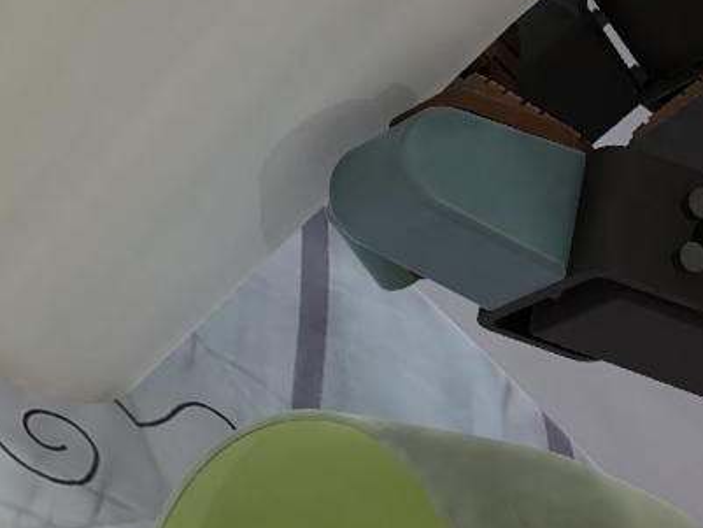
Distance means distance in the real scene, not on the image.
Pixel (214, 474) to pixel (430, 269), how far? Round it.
Approx. 27 cm.
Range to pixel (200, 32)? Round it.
Approx. 48 cm.
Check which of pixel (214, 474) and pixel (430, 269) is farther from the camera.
Pixel (214, 474).
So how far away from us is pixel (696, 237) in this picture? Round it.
Approx. 49 cm.
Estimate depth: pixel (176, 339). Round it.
Approx. 52 cm.
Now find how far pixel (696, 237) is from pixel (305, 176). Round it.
Approx. 5 cm.
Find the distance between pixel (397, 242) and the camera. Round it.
Approx. 49 cm.
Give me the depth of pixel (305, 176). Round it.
Approx. 50 cm.
